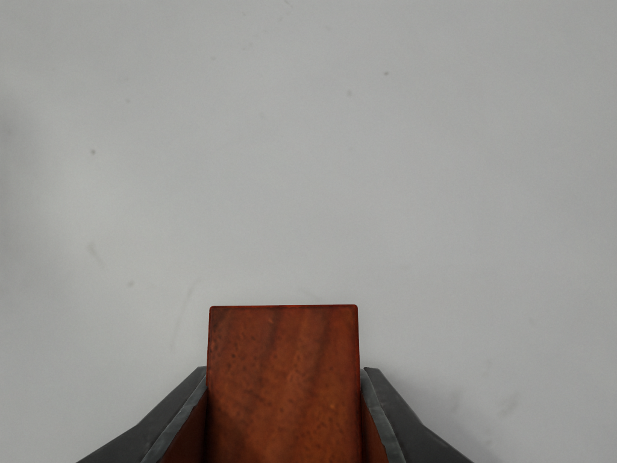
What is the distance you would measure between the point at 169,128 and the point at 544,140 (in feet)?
0.40

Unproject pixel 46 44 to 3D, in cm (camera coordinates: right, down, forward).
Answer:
(-9.4, -6.7, 24.6)

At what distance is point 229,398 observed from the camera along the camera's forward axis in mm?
130

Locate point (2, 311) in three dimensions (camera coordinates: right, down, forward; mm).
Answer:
(-89, 23, 199)

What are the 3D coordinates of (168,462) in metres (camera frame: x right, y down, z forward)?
(-0.021, 0.034, 0.101)

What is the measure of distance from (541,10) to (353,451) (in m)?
0.18

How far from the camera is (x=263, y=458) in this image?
12.6 cm

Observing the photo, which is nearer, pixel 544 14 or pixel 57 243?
pixel 57 243

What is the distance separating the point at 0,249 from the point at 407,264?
12.3cm

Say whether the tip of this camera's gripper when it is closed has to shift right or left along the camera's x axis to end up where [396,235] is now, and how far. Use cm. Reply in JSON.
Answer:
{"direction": "right", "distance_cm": 3.1}

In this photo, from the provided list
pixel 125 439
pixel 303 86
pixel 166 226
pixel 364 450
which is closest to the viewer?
pixel 125 439

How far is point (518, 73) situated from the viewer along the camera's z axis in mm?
232

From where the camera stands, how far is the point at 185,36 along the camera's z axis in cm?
24.6

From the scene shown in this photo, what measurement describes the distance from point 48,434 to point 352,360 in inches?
3.81

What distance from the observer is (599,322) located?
0.19 meters

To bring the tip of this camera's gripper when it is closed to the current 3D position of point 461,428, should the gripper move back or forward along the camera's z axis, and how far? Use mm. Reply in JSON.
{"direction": "forward", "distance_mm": 33}

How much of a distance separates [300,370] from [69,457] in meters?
0.08

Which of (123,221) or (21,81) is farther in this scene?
(21,81)

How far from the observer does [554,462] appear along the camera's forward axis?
17.4 cm

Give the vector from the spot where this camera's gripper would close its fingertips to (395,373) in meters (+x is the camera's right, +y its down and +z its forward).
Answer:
(0.028, 0.012, 0.041)

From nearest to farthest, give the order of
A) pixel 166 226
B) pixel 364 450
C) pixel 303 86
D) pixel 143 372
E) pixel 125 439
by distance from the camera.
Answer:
pixel 125 439
pixel 364 450
pixel 143 372
pixel 166 226
pixel 303 86

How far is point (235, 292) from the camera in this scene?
199mm

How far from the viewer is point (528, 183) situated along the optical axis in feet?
0.70

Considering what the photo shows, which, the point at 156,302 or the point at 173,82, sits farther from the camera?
the point at 173,82

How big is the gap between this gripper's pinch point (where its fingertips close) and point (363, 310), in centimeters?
5.4

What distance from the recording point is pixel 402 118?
0.23 meters

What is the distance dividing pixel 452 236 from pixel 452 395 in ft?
0.16
